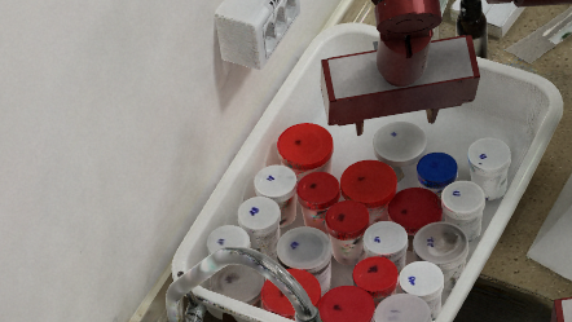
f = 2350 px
please estimate depth for the spot at (176, 36)
Answer in m. No need to be exact.
2.2 metres
Under 0.9 metres from the camera, the bent metal tube at pixel (174, 303)? True or false?
false
How far into the scene is the spot at (319, 216), counting from the camera? Answer in m. No need to be exact.
2.3 metres
